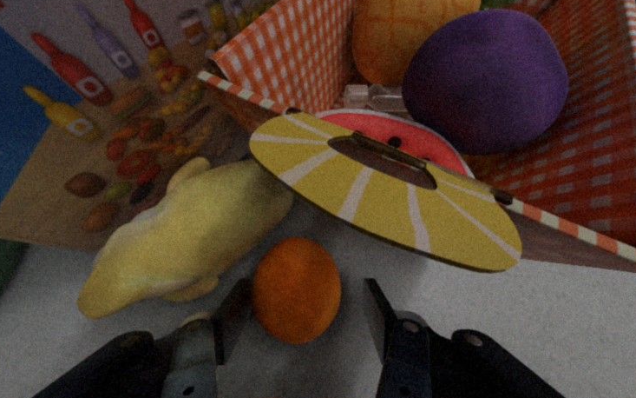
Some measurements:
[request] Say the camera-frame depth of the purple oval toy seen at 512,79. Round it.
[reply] It's about 10 cm away.
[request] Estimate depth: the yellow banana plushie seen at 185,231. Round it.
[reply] The camera is 10 cm from the yellow banana plushie seen at 185,231.
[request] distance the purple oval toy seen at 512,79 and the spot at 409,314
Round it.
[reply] That's roughly 12 cm.
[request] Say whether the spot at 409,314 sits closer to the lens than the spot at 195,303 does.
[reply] yes
